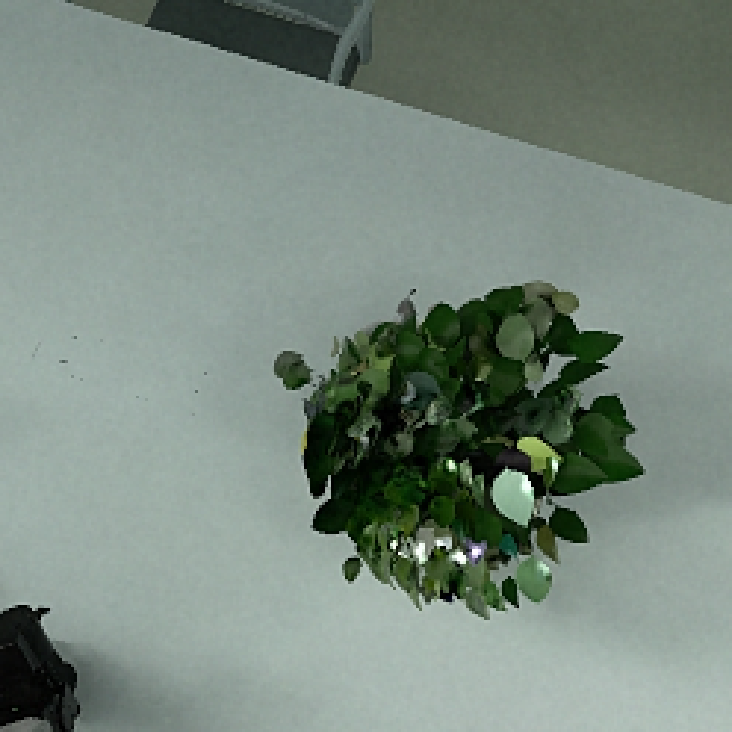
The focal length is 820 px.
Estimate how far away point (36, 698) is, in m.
0.945
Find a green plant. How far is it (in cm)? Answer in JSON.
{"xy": [447, 467], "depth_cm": 96.0}
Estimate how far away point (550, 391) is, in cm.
101.6
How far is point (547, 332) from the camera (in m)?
0.957
